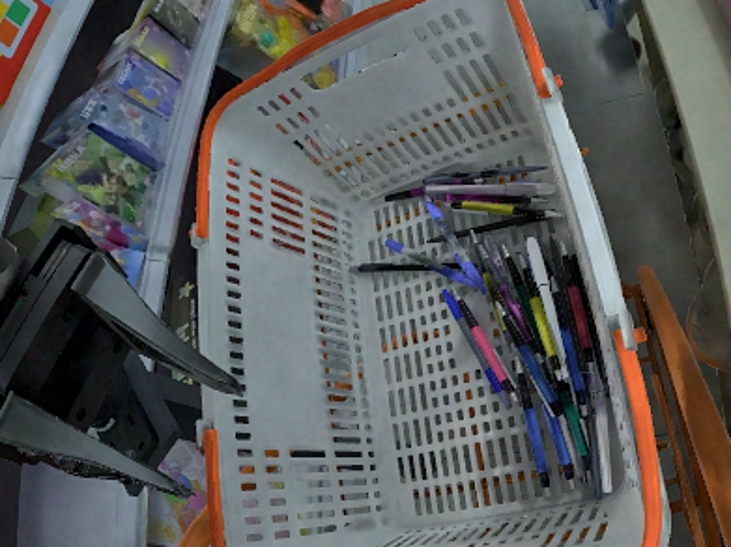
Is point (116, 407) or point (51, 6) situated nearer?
point (116, 407)

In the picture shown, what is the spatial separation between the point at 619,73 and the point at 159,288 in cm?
116.6

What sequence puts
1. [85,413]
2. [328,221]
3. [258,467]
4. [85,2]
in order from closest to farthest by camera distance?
[85,413]
[258,467]
[328,221]
[85,2]

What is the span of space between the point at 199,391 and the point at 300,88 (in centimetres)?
38.7

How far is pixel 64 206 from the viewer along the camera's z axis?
0.917 m

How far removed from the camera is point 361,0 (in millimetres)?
1829

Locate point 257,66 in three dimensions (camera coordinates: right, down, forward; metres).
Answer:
(-0.299, -0.554, 1.495)

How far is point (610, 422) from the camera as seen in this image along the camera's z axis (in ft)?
1.639

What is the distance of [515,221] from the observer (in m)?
0.603

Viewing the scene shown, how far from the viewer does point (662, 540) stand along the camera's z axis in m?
0.272

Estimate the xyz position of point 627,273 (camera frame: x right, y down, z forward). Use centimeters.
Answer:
(54.1, -0.1, 113.1)

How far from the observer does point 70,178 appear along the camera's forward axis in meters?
0.921

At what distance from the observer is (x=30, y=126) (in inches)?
31.73

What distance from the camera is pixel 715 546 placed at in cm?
76.2

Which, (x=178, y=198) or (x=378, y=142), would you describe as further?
(x=178, y=198)

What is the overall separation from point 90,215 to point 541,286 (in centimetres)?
77.7

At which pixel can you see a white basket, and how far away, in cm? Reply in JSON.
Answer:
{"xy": [277, 342], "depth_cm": 55.8}

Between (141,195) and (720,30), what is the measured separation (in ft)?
3.236
